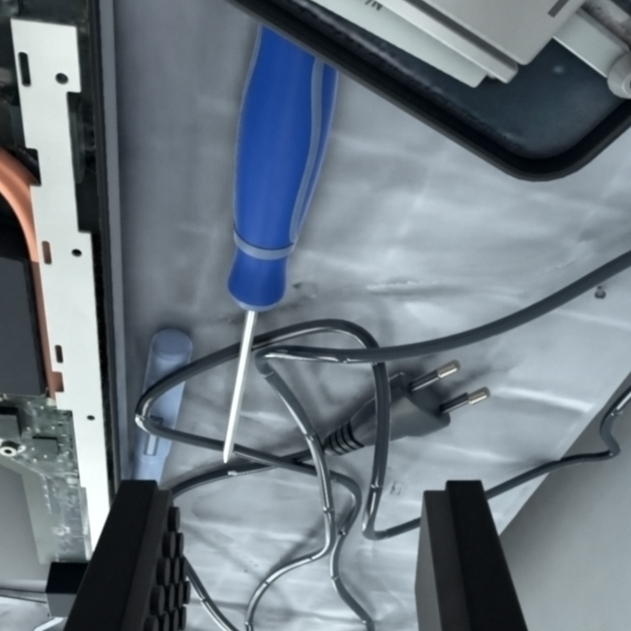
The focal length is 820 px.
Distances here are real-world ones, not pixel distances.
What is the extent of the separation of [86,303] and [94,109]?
60mm

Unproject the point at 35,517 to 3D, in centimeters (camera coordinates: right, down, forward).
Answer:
(-11.1, 8.0, 32.8)

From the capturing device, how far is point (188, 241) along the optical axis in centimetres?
23.6

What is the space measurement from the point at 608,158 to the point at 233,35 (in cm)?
10.3

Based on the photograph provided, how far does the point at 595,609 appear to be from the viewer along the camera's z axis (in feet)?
1.221

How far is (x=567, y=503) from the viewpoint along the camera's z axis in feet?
1.345

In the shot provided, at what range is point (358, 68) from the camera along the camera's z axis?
12.7 centimetres

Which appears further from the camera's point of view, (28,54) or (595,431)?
(595,431)

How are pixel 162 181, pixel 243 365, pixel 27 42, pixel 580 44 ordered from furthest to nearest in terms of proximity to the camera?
pixel 243 365 > pixel 162 181 > pixel 27 42 > pixel 580 44

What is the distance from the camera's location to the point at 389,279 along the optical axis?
249 mm

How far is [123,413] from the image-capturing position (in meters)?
0.276

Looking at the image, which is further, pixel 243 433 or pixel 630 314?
pixel 243 433

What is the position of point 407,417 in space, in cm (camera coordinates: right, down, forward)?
(3.1, 3.4, 27.8)

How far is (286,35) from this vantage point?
123mm

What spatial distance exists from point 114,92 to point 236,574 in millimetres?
260

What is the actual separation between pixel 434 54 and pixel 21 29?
0.087 m

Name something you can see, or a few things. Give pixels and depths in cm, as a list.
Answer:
- black power cord (413, 412): 27.6 cm
- blue screwdriver (273, 96): 18.0 cm

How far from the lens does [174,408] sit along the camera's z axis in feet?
0.902
